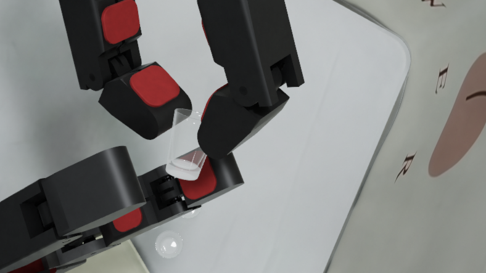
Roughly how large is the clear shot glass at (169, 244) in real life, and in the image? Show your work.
True size ≈ 3.3 cm
Edge pixels: (169, 230), (169, 258)
Size in the image = 258 − 230 = 28 px
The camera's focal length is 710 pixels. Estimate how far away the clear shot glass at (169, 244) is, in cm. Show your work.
Distance = focal length × true size ÷ size in the image = 710 × 3.3 ÷ 28 = 83.7 cm
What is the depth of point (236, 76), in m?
0.43
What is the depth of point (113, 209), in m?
0.43
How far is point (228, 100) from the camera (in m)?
0.45
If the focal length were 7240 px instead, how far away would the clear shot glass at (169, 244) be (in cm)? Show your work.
Distance = focal length × true size ÷ size in the image = 7240 × 3.3 ÷ 28 = 853.3 cm
